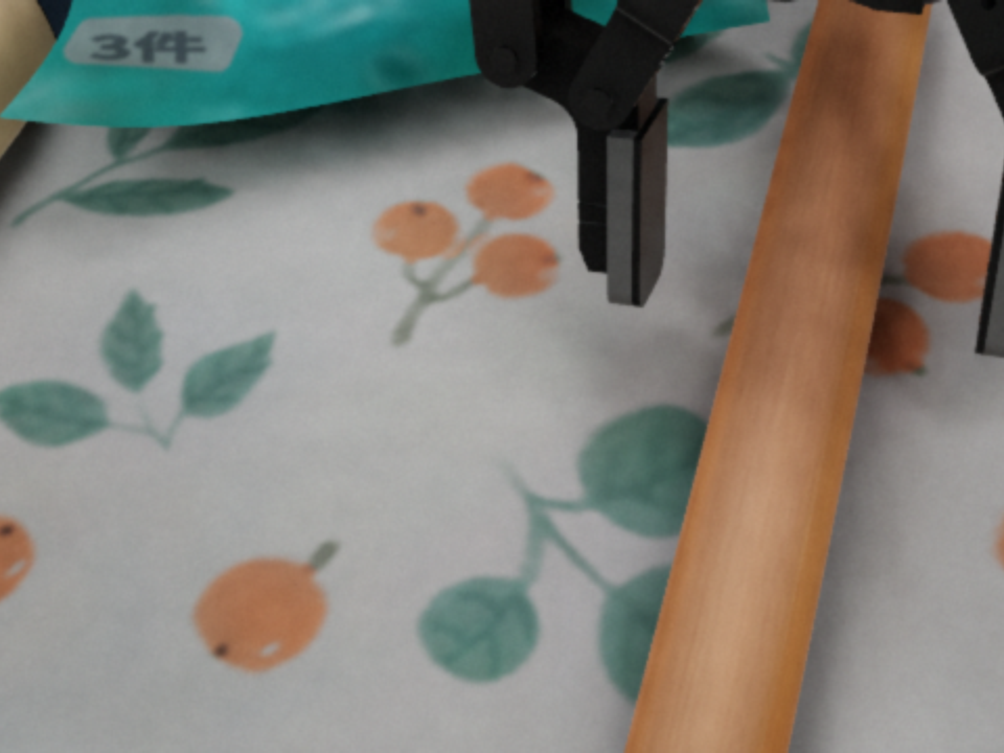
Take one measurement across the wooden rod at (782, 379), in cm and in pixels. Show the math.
Physical size ~ 2.6 cm
Endpoints: (723, 365), (857, 398)
Apparent size = sqrt((857 - 723)**2 + (398 - 365)**2) = 138 px
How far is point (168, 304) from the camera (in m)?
0.352
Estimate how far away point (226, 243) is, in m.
0.363
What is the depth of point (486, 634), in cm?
29.4
